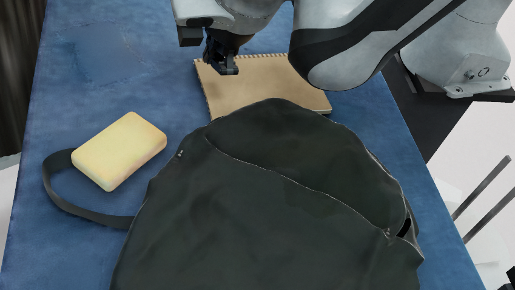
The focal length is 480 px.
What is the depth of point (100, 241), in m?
0.572
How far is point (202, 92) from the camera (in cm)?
77.6
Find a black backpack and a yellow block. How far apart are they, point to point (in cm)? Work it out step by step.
Black backpack: pixel (280, 258), depth ~ 56.2 cm
Yellow block: pixel (121, 147), depth ~ 63.7 cm
Offset across the image ~ 24.1 cm
Depth offset = 63.7 - 56.2 = 7.5 cm
Straight-line distance = sqrt(offset across the image**2 + depth offset**2) = sqrt(24.1**2 + 7.5**2) = 25.2 cm
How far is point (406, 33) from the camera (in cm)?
43.9
